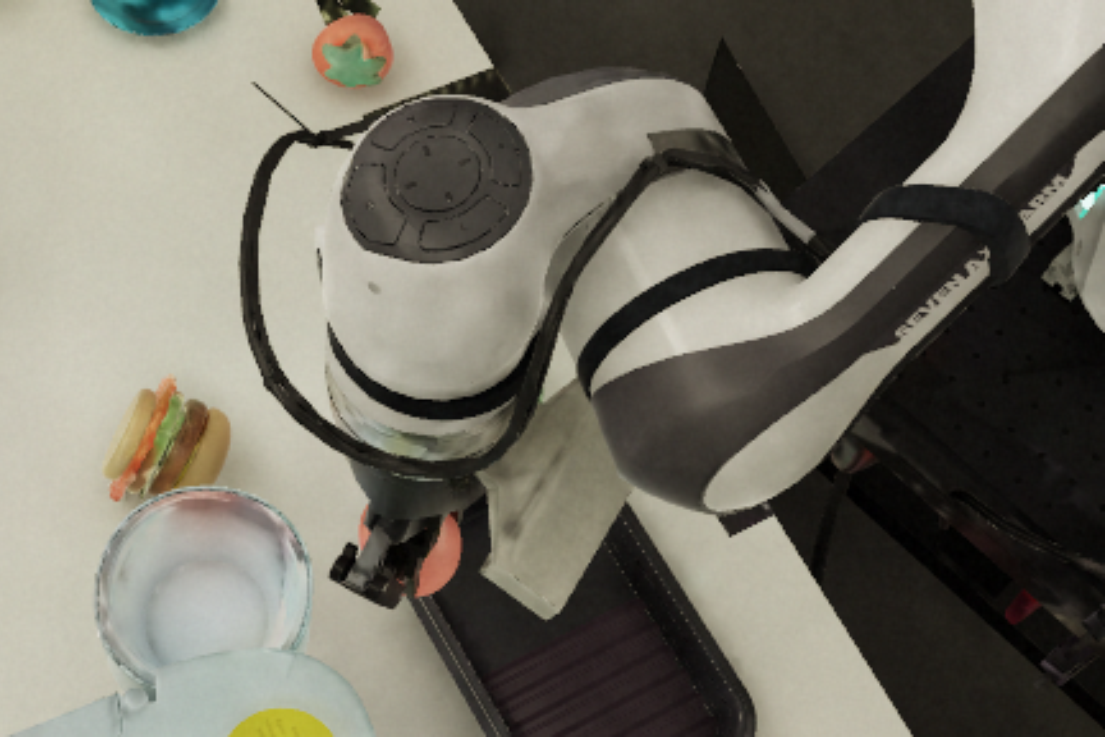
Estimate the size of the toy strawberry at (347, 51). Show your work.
True size ~ 5.9 cm
Opposite edges: (312, 51), (393, 51)
Size in pixels = 393 - 312 = 81 px
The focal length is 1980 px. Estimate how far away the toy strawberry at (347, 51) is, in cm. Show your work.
Depth = focal length * true size / size in pixels = 1980 * 5.9 / 81 = 144.2 cm
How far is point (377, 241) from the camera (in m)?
0.715
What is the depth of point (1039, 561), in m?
1.275
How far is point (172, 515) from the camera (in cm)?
106.0
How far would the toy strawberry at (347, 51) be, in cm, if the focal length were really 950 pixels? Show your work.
Depth = focal length * true size / size in pixels = 950 * 5.9 / 81 = 69.2 cm
